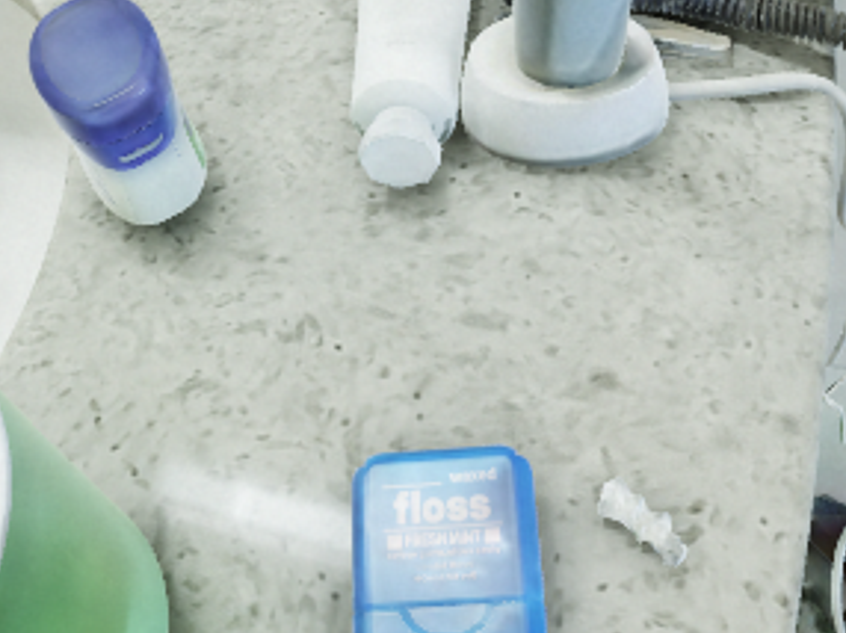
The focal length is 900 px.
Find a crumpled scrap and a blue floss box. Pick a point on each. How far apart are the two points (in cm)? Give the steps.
Crumpled scrap: at (634, 510), depth ≈ 19.7 cm
Blue floss box: at (457, 587), depth ≈ 18.2 cm
Difference across the image ≈ 4.2 cm
Depth difference = 19.7 - 18.2 = 1.5 cm
Total distance = √(difference across the image² + depth difference²) = √(4.2² + 1.5²) = 4.5 cm
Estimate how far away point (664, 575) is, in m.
0.197
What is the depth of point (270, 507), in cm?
21.0
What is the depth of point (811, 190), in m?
0.250
